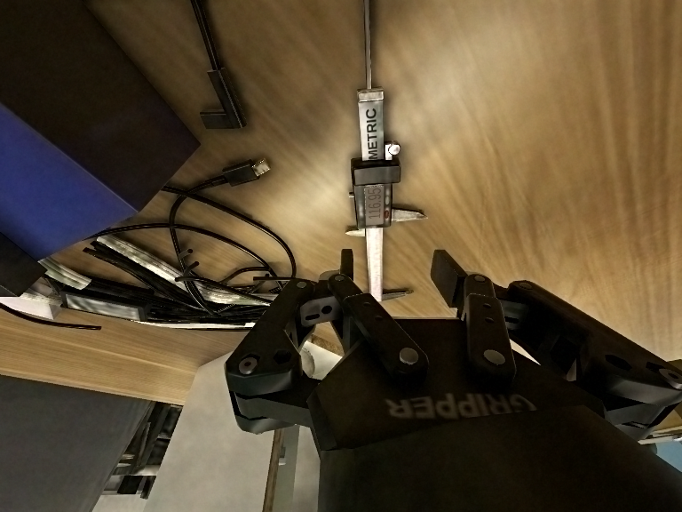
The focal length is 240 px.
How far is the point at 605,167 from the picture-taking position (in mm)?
193

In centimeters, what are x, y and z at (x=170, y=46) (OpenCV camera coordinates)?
(-9.7, -12.0, 14.0)

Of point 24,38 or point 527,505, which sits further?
point 24,38

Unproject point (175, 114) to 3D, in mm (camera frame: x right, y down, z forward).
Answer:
(-110, -94, 163)

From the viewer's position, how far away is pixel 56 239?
0.14 m

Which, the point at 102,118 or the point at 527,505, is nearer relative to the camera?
the point at 527,505

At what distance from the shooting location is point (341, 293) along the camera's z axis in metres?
0.11

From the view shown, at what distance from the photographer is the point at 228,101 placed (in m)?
0.15

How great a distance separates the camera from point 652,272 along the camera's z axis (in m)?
0.29

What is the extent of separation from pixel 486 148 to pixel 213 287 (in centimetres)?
32.1

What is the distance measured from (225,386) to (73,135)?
0.41 metres

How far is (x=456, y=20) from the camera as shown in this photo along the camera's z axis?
0.13 meters

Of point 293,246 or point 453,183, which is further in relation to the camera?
point 293,246

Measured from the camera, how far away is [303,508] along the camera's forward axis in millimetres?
515

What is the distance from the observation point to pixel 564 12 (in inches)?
5.10

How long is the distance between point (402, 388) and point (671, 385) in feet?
0.25

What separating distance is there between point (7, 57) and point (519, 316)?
23.6 centimetres
